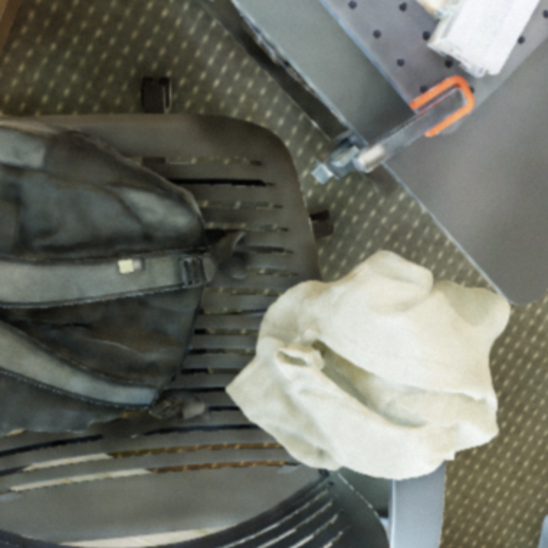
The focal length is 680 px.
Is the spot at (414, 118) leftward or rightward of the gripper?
Right
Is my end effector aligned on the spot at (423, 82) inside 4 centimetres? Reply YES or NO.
NO
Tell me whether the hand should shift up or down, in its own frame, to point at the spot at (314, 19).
Up
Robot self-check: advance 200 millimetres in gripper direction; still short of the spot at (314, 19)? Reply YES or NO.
YES
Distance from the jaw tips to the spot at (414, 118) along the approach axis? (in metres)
0.401 metres
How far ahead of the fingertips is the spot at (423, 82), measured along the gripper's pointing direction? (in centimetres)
43.2 centimetres
